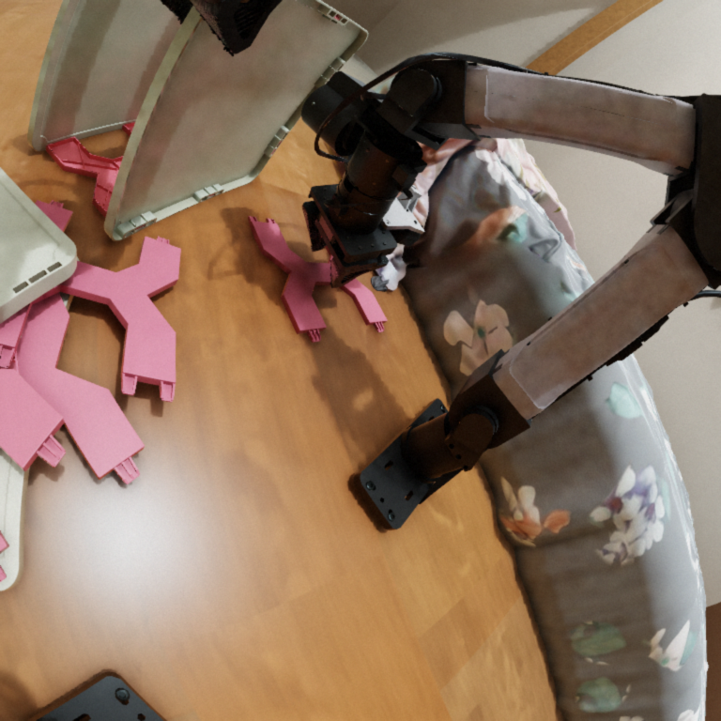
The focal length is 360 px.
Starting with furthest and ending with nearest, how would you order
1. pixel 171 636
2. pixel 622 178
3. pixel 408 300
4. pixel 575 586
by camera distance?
pixel 622 178 > pixel 408 300 > pixel 575 586 > pixel 171 636

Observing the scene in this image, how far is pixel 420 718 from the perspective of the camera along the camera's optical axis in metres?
0.232

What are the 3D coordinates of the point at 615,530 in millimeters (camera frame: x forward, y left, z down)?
(344, -327, 218)

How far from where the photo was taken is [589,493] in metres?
0.369

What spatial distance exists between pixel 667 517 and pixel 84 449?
1.980 ft

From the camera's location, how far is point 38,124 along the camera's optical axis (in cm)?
20.7

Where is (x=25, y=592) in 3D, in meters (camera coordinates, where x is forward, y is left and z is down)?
(0.119, 0.208, 0.145)

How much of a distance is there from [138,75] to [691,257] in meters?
0.582

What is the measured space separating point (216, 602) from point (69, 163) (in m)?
0.453

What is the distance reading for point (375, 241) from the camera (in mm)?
366

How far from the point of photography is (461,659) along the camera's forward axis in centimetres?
30.3

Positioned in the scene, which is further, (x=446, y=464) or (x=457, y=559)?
(x=457, y=559)

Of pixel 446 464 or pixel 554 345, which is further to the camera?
pixel 446 464

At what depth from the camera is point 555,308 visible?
40.8 cm

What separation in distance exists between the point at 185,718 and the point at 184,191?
48.8 cm

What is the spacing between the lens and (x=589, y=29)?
949 millimetres

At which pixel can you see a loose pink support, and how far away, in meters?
(135, 285), 0.255 meters

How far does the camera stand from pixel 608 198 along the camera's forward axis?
1280mm
